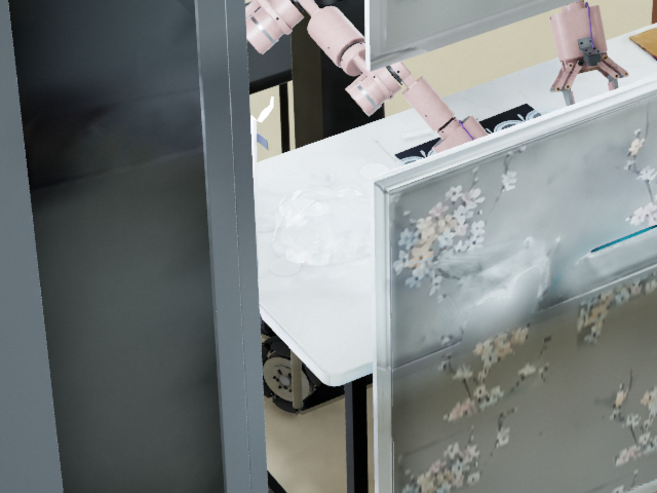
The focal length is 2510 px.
how far away is point (129, 169) from the camera in this shot
Report lengths in m. Digits only.
3.60
Point (152, 288) to the black board @ (498, 118), how far? Report lengths in m. Digits only.
1.14
Camera-to-black board @ (498, 118) range? Report lengths in m. Digits only.
4.67
Estimate depth: point (142, 413). Report lengths in m. Digits only.
3.86
Please report the distance between the lens and point (593, 19). Report lengths in m. Digits only.
4.29
Please tell me the depth of point (175, 233) as seen from the camera. Report lengths in m. Digits only.
3.71
